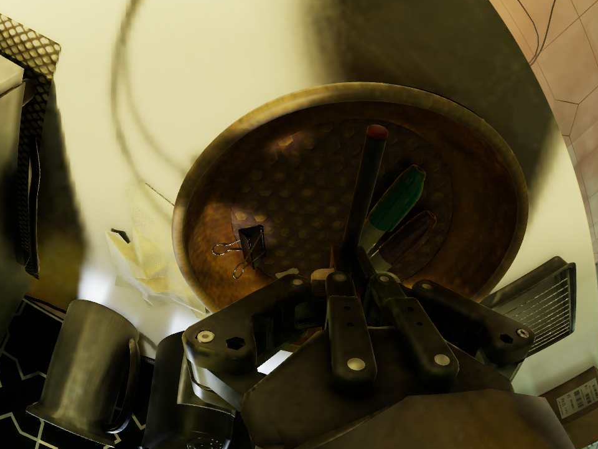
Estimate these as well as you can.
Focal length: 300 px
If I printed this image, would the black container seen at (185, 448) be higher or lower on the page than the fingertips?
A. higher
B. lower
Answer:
B.
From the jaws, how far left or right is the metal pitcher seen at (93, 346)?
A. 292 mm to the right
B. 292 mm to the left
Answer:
B.
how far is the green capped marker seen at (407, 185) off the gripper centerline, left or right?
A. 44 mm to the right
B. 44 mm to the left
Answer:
A.
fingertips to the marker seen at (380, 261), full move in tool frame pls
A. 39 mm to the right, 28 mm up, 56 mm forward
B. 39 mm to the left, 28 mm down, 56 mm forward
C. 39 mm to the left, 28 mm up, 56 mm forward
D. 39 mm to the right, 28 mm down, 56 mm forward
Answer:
D.
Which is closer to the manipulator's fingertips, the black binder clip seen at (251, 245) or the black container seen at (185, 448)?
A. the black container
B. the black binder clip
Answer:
B.
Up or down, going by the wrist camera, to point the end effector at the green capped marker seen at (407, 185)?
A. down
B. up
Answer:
B.
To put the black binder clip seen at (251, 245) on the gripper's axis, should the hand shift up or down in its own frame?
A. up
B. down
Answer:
B.
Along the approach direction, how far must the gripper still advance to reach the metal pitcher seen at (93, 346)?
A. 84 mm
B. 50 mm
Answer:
A.
